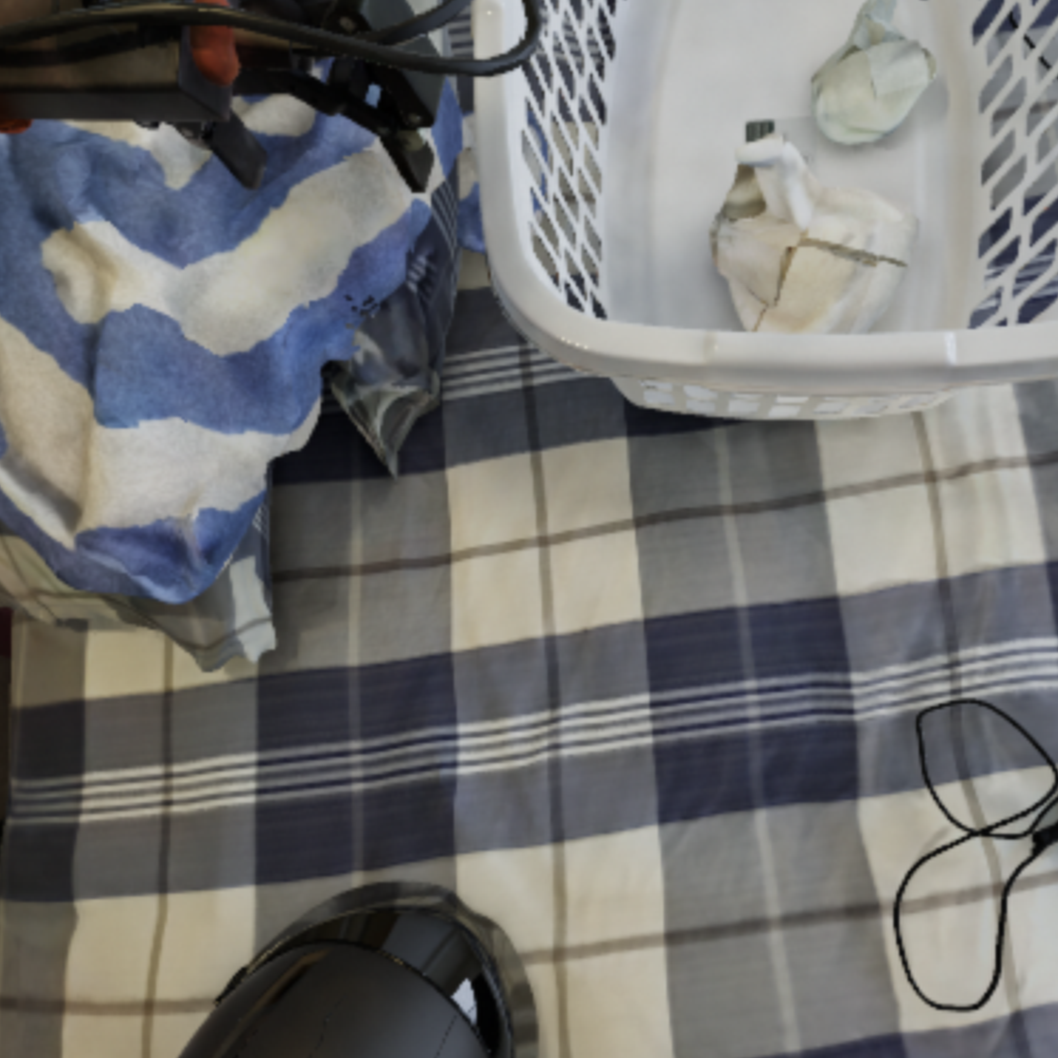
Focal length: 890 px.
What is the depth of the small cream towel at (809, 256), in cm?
69.3
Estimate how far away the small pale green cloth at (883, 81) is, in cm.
75.5
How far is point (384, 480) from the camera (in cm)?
76.6
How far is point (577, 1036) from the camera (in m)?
0.64
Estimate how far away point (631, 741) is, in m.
0.69
